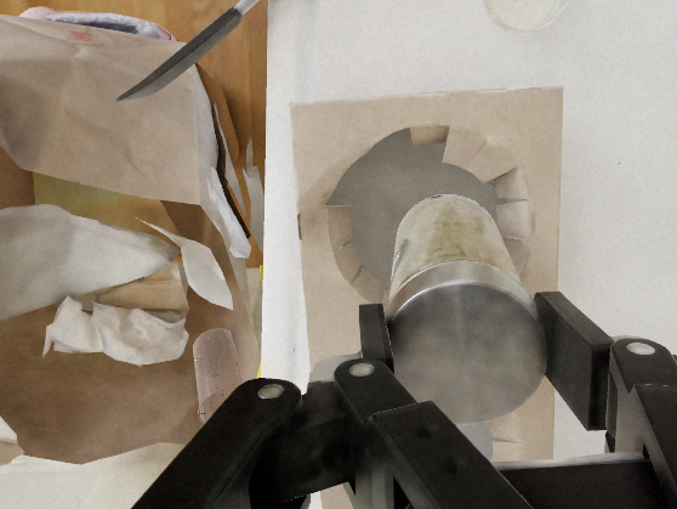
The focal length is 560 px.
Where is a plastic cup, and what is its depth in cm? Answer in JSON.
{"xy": [209, 357], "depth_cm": 52.7}
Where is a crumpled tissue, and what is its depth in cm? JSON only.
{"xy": [118, 331], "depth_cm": 52.1}
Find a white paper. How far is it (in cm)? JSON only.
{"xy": [34, 252], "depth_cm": 47.3}
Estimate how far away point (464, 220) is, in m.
0.194
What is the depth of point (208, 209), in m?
0.431
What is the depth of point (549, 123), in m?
0.220
